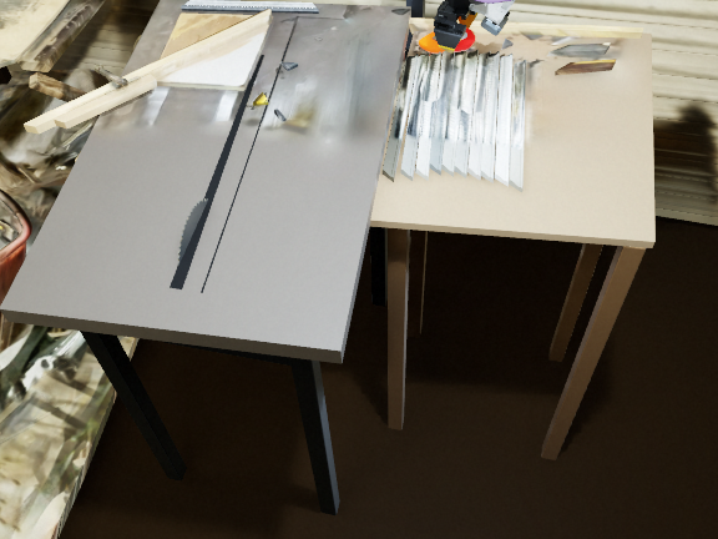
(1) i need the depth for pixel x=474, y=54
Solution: 1.68 metres
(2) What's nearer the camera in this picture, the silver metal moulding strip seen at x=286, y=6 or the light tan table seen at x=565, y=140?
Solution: the light tan table
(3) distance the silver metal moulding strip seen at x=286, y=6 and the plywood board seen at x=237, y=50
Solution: 0.20 metres
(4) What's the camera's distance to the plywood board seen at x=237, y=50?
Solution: 1.67 metres
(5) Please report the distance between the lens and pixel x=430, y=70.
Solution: 1.65 metres
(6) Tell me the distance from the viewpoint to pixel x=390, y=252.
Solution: 1.53 metres
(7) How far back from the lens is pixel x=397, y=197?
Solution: 1.44 metres
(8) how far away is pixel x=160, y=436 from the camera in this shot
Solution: 1.88 metres
